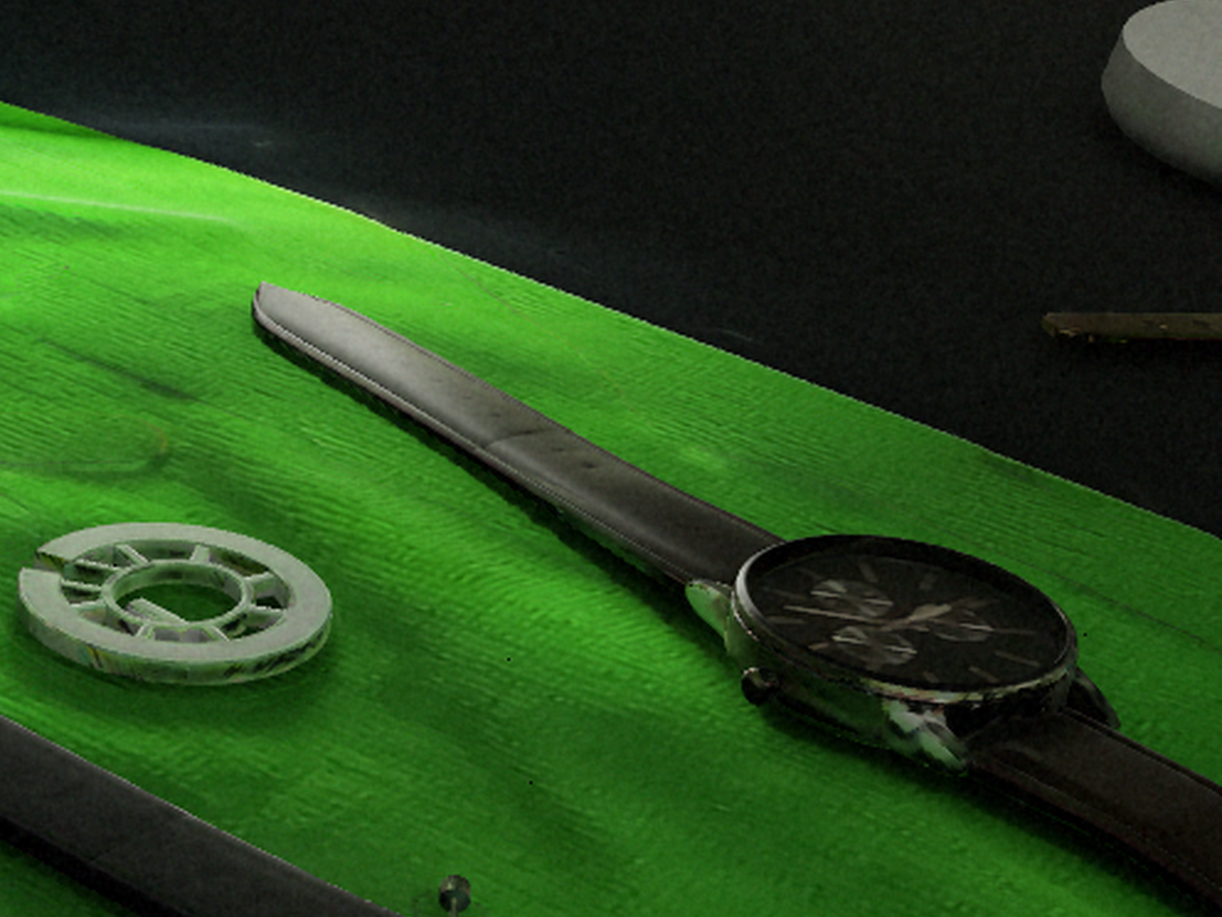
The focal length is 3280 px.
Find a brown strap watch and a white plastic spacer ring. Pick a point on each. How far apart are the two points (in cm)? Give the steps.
Brown strap watch: pixel (905, 656), depth ≈ 38.0 cm
White plastic spacer ring: pixel (136, 639), depth ≈ 37.7 cm
Gap across the image ≈ 8.9 cm
Depth gap = 38.0 − 37.7 = 0.3 cm
Straight-line distance = √(gap across the image² + depth gap²) = √(8.9² + 0.3²) = 8.9 cm
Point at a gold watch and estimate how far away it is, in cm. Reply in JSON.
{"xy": [1097, 331], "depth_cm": 51.1}
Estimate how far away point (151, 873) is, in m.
0.331
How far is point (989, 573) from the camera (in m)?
0.400
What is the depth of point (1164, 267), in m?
0.548
